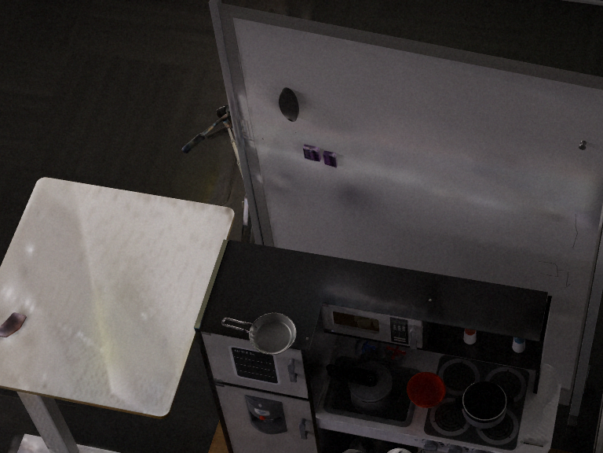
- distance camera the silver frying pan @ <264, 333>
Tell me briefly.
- The silver frying pan @ <264, 333> sits about 3.75 m away.
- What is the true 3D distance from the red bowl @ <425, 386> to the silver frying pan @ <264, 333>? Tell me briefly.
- Around 0.55 m.
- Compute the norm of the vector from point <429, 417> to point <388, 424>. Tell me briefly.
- The distance is about 0.12 m.
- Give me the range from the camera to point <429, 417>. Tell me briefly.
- It's 3.98 m away.
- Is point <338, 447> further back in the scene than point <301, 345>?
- yes
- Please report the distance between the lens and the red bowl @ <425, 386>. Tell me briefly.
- Around 4.02 m.
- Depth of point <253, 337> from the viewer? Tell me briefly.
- It's about 3.73 m away.
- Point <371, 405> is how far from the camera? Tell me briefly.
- Its depth is about 4.01 m.
